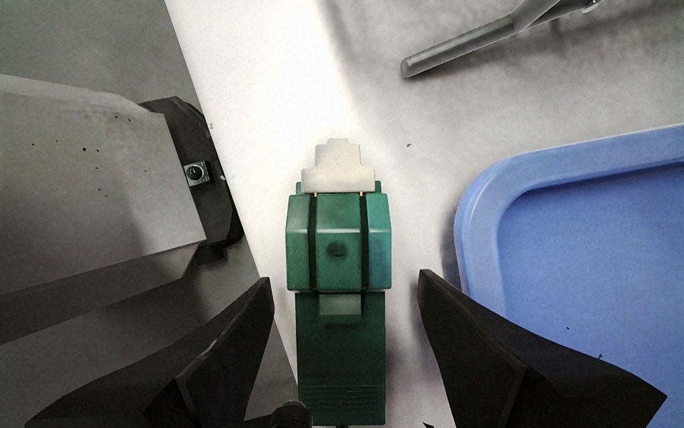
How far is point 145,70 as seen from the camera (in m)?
0.879

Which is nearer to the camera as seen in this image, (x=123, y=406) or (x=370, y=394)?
(x=123, y=406)

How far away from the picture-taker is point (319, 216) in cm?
10.1

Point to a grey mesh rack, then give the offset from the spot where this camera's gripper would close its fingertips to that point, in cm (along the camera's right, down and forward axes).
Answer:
(488, 34), offset (7.1, -12.4, 0.1)

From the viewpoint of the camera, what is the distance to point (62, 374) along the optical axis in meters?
0.919

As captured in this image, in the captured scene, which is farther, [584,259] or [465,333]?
[584,259]

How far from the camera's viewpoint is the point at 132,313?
91.0 centimetres

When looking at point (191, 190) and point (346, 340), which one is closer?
point (346, 340)

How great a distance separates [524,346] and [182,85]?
3.688 feet

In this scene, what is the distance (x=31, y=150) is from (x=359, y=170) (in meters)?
0.796

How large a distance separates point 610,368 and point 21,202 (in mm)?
836

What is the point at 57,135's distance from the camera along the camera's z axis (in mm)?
571

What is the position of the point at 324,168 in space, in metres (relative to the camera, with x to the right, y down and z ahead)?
(-0.008, -0.020, 0.112)

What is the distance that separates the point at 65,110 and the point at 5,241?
316mm

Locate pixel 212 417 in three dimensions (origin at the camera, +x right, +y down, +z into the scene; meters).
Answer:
(-0.034, 0.054, 0.067)

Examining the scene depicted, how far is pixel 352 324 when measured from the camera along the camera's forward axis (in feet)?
0.372

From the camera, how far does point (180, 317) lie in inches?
35.85

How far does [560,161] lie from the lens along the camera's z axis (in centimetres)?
11.1
